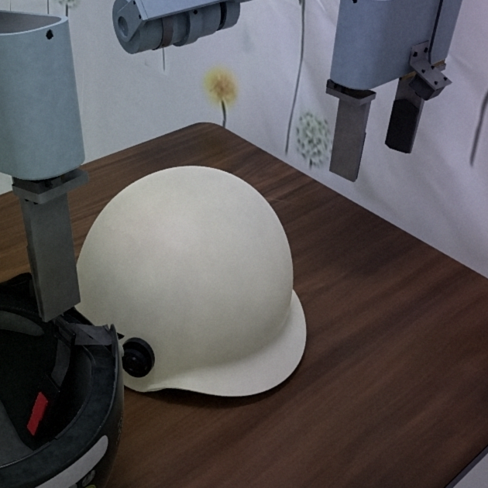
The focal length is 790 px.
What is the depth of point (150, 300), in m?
0.674
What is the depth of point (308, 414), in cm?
70.5
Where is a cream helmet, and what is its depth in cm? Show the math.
Location: (232, 321)
Endpoints: (159, 171), (207, 394)
Apparent size = √((207 - 159)² + (394 - 171)²) = 228 px
Physical size ≈ 20.5 cm
Depth = focal length · physical size / apparent size = 790 · 20.5 / 228 = 71.0 cm
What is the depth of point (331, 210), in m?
0.992
